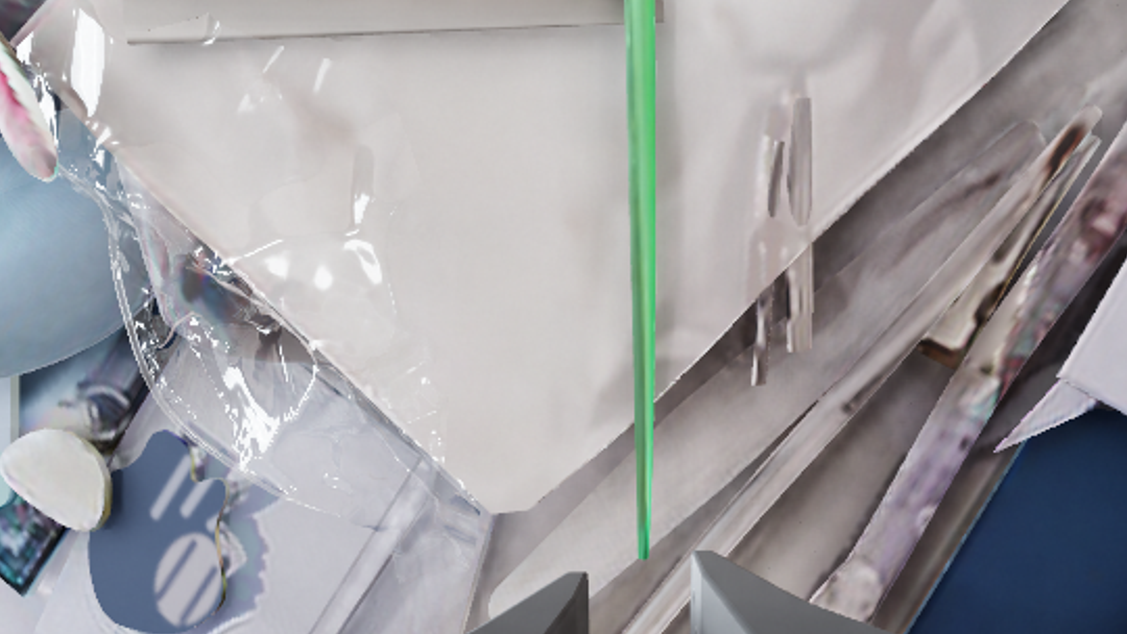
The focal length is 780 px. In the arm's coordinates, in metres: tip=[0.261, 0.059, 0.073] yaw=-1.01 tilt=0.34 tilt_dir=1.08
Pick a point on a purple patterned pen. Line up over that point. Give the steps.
Purple patterned pen: pixel (900, 524)
Where the gripper would land: (684, 538)
Gap right in the image ≈ 0.037 m
Gap up in the image ≈ 0.005 m
Image right, in the arm's axes = (cos(yaw), sin(yaw)) = (cos(-1.01), sin(-1.01)) = (0.532, -0.847)
Image up, in the arm's axes = (-sin(yaw), cos(yaw)) = (0.847, 0.532)
Move = gap right × image right + gap up × image up = 0.037 × (0.532, -0.847) + 0.005 × (0.847, 0.532) = (0.024, -0.029) m
Goal = tip + move = (0.261, 0.059) + (0.024, -0.029) = (0.285, 0.030) m
Length of the move = √(0.024² + (-0.029)²) = 0.038 m
Lined up before moving (within 0.02 m)? 0.038 ≥ 0.02, so no
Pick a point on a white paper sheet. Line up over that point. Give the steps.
White paper sheet: pixel (1063, 395)
Where the gripper would land: (684, 538)
Gap right in the image ≈ 0.064 m
Gap up in the image ≈ 0.027 m
Image right, in the arm's axes = (cos(yaw), sin(yaw)) = (cos(-1.01), sin(-1.01)) = (0.532, -0.847)
Image up, in the arm's axes = (-sin(yaw), cos(yaw)) = (0.847, 0.532)
Move = gap right × image right + gap up × image up = 0.064 × (0.532, -0.847) + 0.027 × (0.847, 0.532) = (0.057, -0.040) m
Goal = tip + move = (0.261, 0.059) + (0.057, -0.040) = (0.318, 0.019) m
Length of the move = √(0.057² + (-0.040)²) = 0.070 m
Lined up before moving (within 0.02 m)? 0.070 ≥ 0.02, so no
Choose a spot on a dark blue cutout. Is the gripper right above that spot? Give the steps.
Dark blue cutout: pixel (157, 559)
Where the gripper would land: (684, 538)
Gap right in the image ≈ -0.104 m
Gap up in the image ≈ -0.006 m
Image right, in the arm's axes = (cos(yaw), sin(yaw)) = (cos(-1.01), sin(-1.01)) = (0.532, -0.847)
Image up, in the arm's axes = (-sin(yaw), cos(yaw)) = (0.847, 0.532)
Move = gap right × image right + gap up × image up = -0.104 × (0.532, -0.847) + (-0.006) × (0.847, 0.532) = (-0.060, 0.085) m
Goal = tip + move = (0.261, 0.059) + (-0.060, 0.085) = (0.201, 0.144) m
Length of the move = √((-0.060)² + 0.085²) = 0.104 m
Lined up (within 0.02 m)? 0.104 ≥ 0.02, so no
